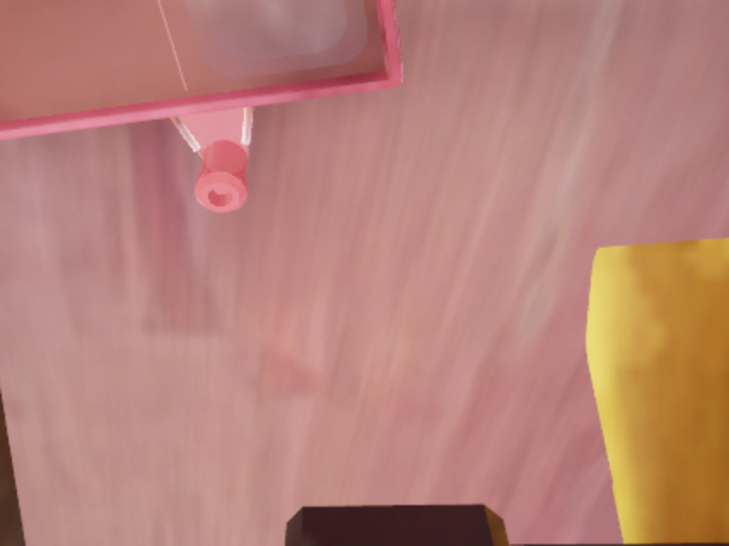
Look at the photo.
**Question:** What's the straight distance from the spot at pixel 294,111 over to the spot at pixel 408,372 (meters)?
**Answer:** ~0.095 metres

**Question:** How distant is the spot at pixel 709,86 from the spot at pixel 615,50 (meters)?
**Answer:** Around 0.024 metres.

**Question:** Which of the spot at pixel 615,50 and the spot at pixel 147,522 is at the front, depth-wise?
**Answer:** The spot at pixel 615,50 is in front.

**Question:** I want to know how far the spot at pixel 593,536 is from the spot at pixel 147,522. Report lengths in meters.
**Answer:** 0.153 metres

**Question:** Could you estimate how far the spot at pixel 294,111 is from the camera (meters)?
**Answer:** 0.228 metres from the camera.

